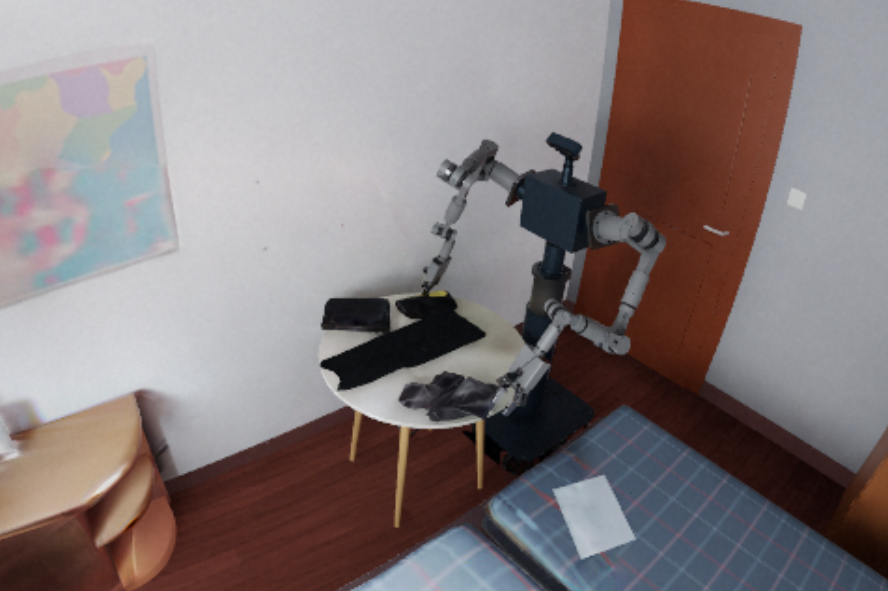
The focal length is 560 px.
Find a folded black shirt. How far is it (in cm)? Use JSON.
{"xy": [359, 319], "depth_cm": 215.9}
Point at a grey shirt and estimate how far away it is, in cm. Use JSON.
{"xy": [456, 390], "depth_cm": 182.6}
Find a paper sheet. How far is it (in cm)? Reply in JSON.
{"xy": [590, 500], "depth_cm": 167.5}
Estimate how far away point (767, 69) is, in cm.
210.9
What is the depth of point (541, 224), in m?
2.048
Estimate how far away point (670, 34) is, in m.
2.478
